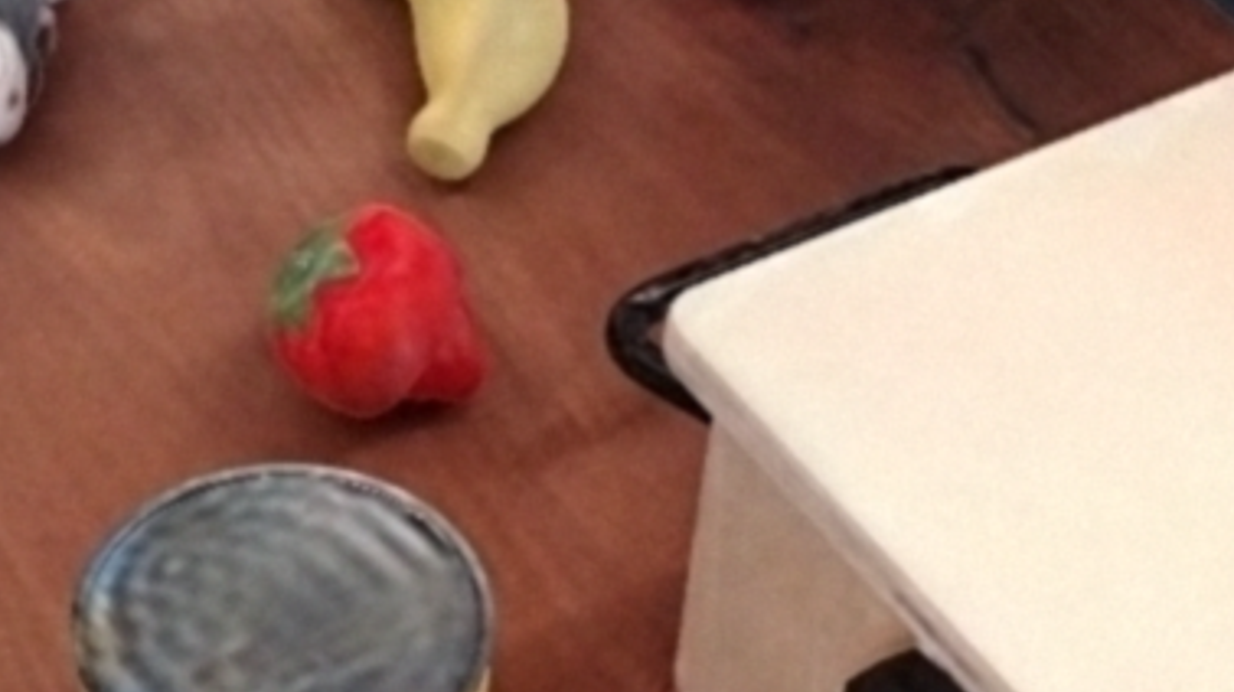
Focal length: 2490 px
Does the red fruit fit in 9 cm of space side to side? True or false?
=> true
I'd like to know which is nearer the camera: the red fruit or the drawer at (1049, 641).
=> the drawer
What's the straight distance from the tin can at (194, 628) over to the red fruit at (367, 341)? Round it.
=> 9 cm
